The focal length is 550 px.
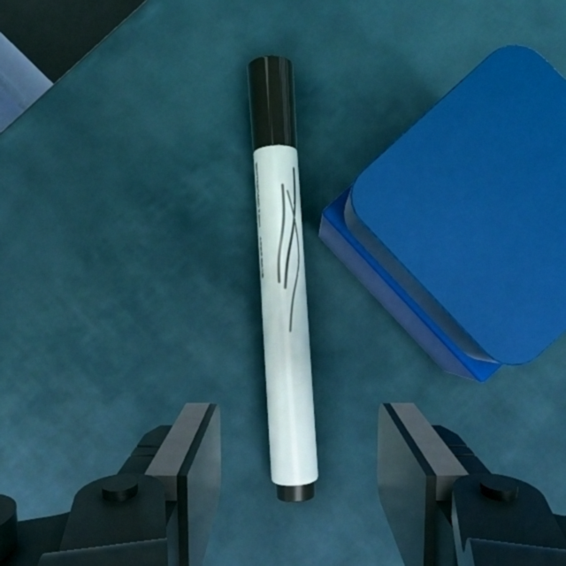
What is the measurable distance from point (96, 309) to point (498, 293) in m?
0.134

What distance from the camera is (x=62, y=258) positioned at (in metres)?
0.198

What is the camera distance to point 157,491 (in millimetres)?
77

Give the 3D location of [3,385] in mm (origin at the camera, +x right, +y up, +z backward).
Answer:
(-99, -36, -195)

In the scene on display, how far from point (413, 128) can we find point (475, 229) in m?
0.029

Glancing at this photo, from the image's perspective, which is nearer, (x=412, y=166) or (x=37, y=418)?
(x=412, y=166)

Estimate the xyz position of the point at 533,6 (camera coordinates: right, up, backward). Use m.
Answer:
(0.090, 0.100, -0.199)

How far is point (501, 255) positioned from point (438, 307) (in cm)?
1.9

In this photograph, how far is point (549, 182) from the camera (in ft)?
0.435

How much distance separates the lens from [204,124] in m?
0.200

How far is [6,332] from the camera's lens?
197 millimetres

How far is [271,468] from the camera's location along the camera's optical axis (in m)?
0.178

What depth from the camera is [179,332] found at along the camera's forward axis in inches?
7.65

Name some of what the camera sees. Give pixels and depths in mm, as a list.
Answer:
- blue block (485, 304): 131 mm

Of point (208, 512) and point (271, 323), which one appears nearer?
point (208, 512)

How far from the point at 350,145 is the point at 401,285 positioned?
68 mm

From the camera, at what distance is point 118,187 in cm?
19.9

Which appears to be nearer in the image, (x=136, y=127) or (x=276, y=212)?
(x=276, y=212)
